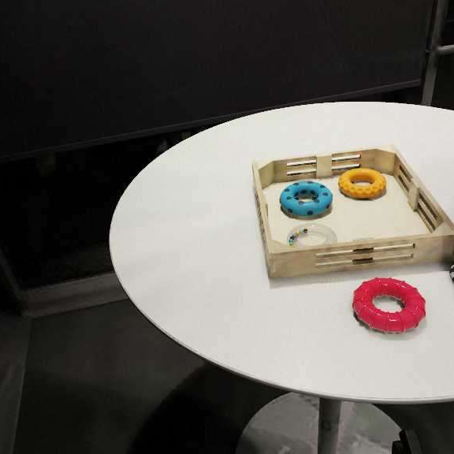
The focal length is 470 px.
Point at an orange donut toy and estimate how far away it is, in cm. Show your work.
Position in the image: (344, 186)
Opposite edges: (338, 183), (386, 183)
Size in pixels = 386 - 338 = 48 px
Physical size ≈ 8.6 cm
Distance = focal length × physical size / size in pixels = 470 × 8.6 / 48 = 84.2 cm
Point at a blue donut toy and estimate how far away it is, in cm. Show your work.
Position in the image: (326, 195)
Opposite edges: (279, 199), (332, 199)
Size in pixels = 332 - 279 = 53 px
Physical size ≈ 9.7 cm
Distance = focal length × physical size / size in pixels = 470 × 9.7 / 53 = 86.0 cm
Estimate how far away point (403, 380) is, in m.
0.572
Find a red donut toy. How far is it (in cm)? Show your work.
Position in the image: (404, 294)
Opposite edges: (352, 305), (424, 305)
Size in pixels = 424 - 352 = 72 px
Physical size ≈ 9.3 cm
Distance = focal length × physical size / size in pixels = 470 × 9.3 / 72 = 60.7 cm
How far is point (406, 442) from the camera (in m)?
0.572
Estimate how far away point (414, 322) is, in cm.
61.7
